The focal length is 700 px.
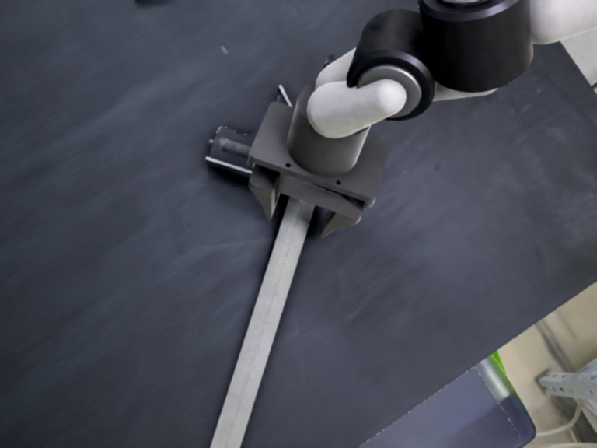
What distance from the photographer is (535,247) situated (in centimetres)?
65.4

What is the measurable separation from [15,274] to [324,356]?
0.279 meters

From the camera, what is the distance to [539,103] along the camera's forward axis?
2.233ft

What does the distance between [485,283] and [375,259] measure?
10.4 centimetres

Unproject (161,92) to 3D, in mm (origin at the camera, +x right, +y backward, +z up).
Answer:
(-127, -654, 122)

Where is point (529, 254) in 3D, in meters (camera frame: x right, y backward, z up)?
(0.214, -0.652, -0.028)

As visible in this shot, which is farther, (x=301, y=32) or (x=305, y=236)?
(x=301, y=32)

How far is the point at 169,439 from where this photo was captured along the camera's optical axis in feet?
1.962

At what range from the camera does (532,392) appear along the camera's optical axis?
144.6 centimetres

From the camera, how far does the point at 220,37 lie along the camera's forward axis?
0.668m

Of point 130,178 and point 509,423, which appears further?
point 509,423

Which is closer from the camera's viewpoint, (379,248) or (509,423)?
(379,248)

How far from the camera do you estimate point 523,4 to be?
1.308 feet

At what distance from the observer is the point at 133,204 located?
63.2cm

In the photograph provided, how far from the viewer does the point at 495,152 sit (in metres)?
0.668

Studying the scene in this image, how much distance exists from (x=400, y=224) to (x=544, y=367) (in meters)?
0.956

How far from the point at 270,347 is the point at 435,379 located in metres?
0.149
